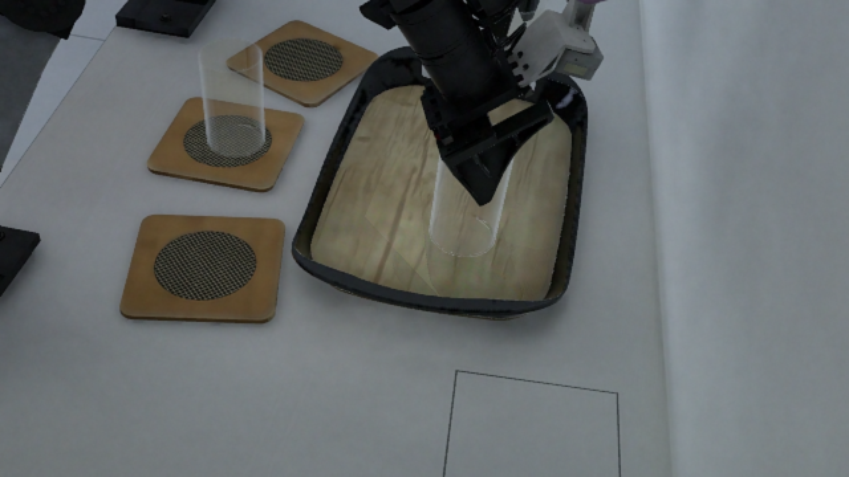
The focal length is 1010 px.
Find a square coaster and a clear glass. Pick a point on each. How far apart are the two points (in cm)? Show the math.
Square coaster: at (191, 253), depth ≈ 102.9 cm
Clear glass: at (242, 129), depth ≈ 112.3 cm
Gap in the image plane ≈ 14.1 cm
Depth gap = 112.3 − 102.9 = 9.4 cm
Distance = √(gap in the image plane² + depth gap²) = √(14.1² + 9.4²) = 16.9 cm
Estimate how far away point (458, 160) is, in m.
0.858
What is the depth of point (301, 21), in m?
1.380
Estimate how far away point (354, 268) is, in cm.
103.1
